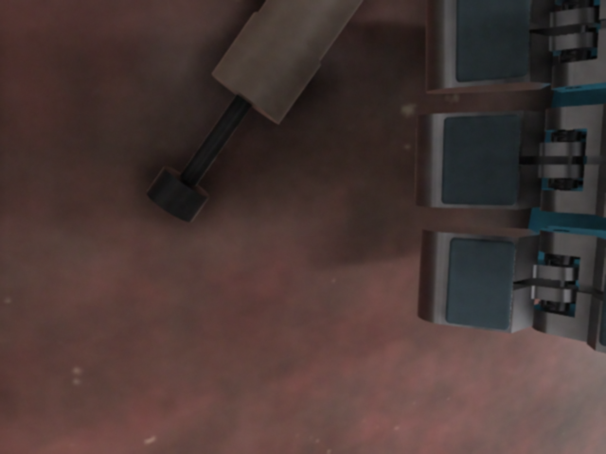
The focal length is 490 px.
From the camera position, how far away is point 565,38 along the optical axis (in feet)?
0.386

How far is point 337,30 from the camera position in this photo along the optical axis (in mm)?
122

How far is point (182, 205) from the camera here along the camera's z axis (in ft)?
0.405

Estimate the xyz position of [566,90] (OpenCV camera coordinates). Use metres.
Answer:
(0.069, -0.036, 0.129)

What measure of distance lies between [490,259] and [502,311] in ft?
0.043

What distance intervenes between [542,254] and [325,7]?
0.125m

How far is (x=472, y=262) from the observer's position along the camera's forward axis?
122 millimetres

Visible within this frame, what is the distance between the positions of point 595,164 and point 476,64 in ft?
0.126

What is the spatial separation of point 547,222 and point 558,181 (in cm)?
6.0

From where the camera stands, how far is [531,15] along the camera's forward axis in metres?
0.113

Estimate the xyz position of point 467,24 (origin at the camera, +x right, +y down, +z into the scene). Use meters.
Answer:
(0.039, -0.048, 0.116)

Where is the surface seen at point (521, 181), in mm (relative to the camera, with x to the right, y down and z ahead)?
(54, -11, 122)

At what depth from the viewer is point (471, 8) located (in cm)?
11.5

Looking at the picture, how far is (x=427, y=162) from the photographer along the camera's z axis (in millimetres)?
129

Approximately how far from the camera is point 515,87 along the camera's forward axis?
0.127 metres

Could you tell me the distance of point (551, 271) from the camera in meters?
0.124

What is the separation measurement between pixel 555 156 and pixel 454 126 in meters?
0.028

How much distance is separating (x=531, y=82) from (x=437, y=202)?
36 millimetres
